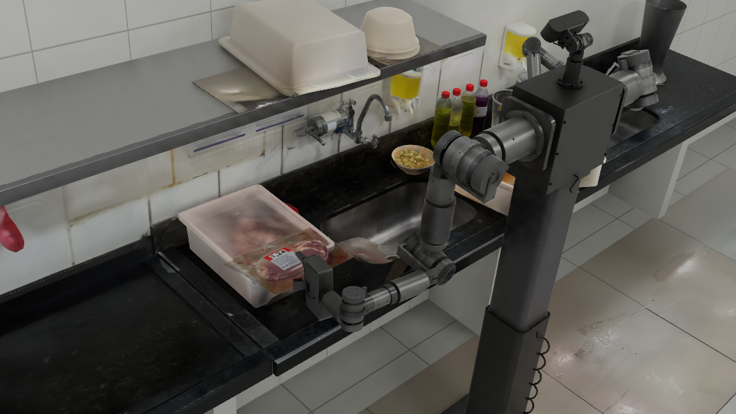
Q: The upturned tray at [284, 33] width?
A: Roughly 0.38 m.
Q: What is the depth value of the pinkish-white plastic tub at [255, 217]?
A: Roughly 2.47 m.
Q: distance the water filter at [313, 123] and the upturned tray at [284, 33]
A: Roughly 0.62 m.
Q: What's the distance from my viewpoint to the upturned basins at [383, 34]?
A: Roughly 2.25 m.
